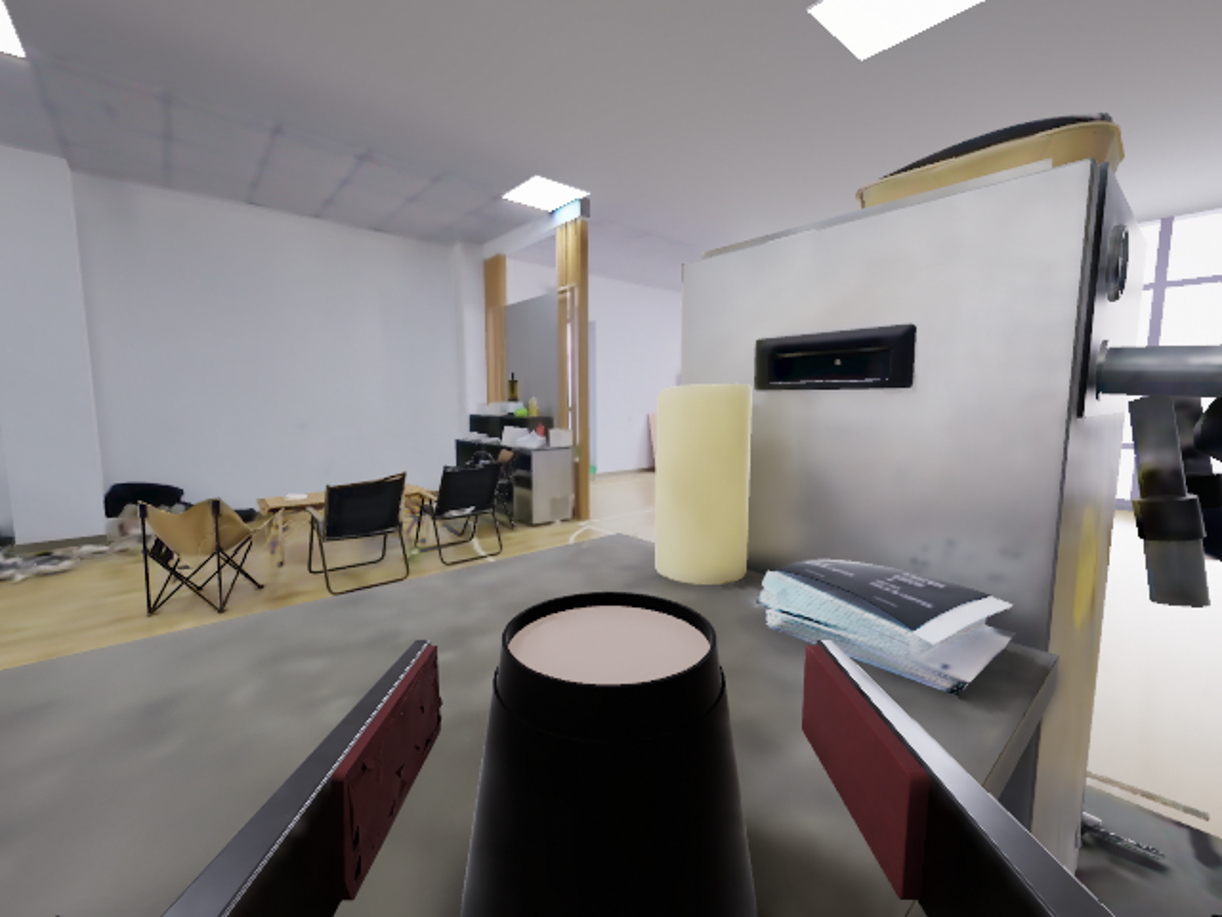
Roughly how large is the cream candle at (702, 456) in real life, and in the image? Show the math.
True size: about 14.6 cm
Endpoints: (700, 584), (704, 384)
Size in pixels = sqrt((704 - 700)^2 + (584 - 384)^2) = 200 px
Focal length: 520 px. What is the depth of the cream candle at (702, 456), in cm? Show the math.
Depth = focal length * true size / size in pixels = 520 * 14.6 / 200 = 38.0 cm
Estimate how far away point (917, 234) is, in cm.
33.2
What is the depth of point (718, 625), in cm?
31.6
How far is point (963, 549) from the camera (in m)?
0.33
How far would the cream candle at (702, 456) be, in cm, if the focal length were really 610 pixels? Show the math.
Depth = focal length * true size / size in pixels = 610 * 14.6 / 200 = 44.5 cm
